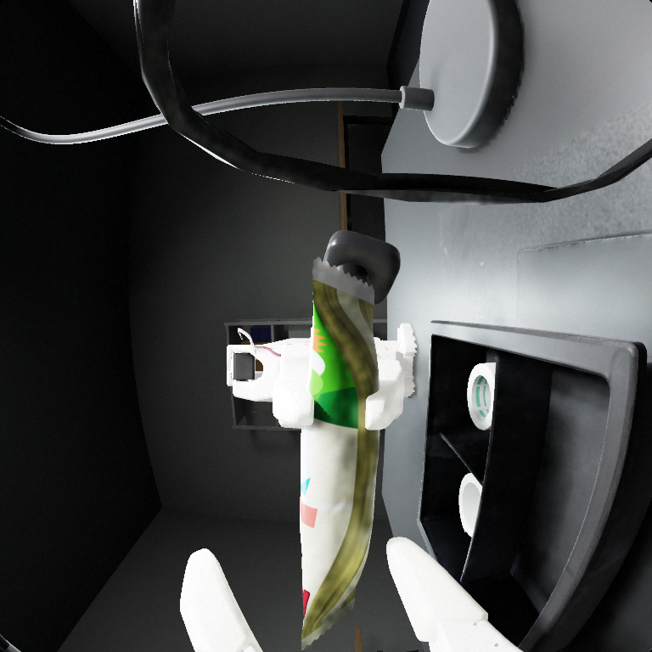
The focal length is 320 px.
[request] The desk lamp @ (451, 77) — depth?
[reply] About 0.174 metres.
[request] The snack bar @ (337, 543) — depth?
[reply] About 0.091 metres.
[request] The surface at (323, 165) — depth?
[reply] About 0.044 metres.
